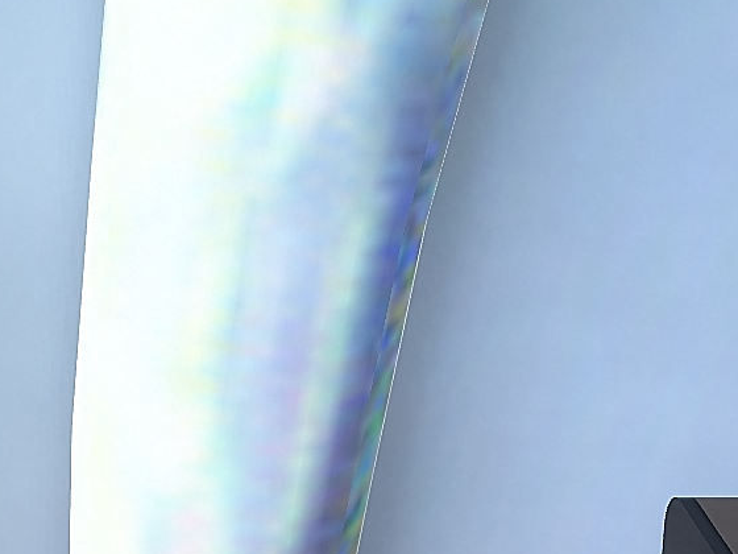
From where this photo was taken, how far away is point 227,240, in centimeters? 18.6 cm
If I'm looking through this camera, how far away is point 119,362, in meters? 0.197 m
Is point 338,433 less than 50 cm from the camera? Yes
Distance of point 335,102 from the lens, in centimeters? 18.1 cm
